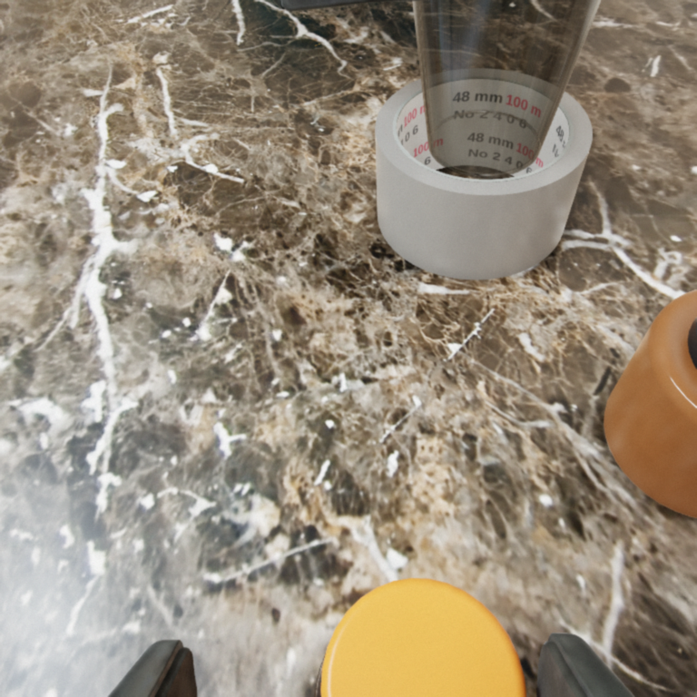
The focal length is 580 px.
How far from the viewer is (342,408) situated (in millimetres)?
238

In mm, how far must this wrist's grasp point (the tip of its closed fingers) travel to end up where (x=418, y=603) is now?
14

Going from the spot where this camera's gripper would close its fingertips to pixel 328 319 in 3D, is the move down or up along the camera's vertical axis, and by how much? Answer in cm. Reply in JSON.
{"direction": "up", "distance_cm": 6.5}

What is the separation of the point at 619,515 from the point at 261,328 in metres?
0.16

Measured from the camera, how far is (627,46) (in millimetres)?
385

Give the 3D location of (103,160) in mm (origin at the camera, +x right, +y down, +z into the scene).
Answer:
(-146, -112, 347)

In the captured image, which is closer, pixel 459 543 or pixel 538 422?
pixel 459 543

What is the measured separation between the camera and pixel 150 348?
262 millimetres

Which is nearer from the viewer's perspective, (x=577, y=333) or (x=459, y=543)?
(x=459, y=543)

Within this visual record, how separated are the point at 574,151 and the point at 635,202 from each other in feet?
0.24

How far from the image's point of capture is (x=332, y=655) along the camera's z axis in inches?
3.77

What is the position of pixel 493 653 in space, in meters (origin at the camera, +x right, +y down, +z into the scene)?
(0.023, 0.049, 0.094)

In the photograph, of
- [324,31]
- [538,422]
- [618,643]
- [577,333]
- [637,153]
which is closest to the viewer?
[618,643]

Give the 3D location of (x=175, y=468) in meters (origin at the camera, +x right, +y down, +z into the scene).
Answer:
(-0.067, 0.047, 0.227)

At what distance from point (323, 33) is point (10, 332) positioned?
0.983 feet

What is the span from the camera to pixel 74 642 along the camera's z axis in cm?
19.2

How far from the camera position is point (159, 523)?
0.21 m

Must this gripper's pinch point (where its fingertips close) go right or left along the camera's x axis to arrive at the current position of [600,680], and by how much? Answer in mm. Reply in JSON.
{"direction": "right", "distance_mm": 33}

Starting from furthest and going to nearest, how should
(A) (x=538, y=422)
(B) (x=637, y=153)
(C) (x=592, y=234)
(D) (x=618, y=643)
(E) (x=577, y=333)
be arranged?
(B) (x=637, y=153)
(C) (x=592, y=234)
(E) (x=577, y=333)
(A) (x=538, y=422)
(D) (x=618, y=643)

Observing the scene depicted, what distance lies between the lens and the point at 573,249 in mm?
282

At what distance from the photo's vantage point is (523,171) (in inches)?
12.12

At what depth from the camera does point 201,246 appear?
0.30m

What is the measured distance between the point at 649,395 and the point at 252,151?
0.26 meters

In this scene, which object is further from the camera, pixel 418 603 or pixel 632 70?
pixel 632 70

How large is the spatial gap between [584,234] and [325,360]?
0.476 feet

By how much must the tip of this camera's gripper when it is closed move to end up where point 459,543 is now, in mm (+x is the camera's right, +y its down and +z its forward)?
(37, 16, 109)

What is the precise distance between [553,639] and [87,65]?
459 millimetres
